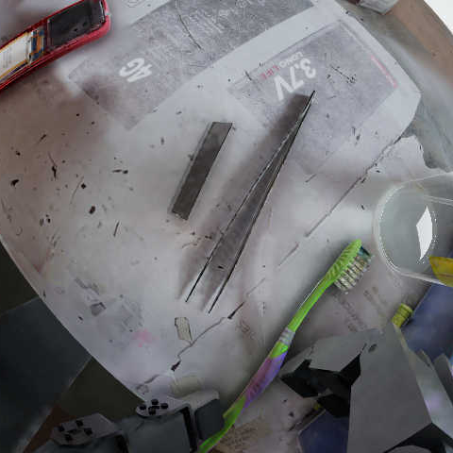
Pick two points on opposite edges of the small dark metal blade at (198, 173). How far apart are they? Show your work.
Physical size: about 5.8 cm
Edge pixels: (178, 216), (222, 122)
Size in the image = sqrt((222 - 178)^2 + (216 - 122)^2) = 104 px
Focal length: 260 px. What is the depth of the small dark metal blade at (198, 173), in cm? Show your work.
Distance = focal length * physical size / size in the image = 260 * 5.8 / 104 = 14.5 cm
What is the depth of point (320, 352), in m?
0.116
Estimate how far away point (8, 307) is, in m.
0.450
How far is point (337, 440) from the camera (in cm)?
11.9
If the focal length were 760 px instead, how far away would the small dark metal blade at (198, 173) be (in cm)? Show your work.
Distance = focal length * physical size / size in the image = 760 * 5.8 / 104 = 42.4 cm
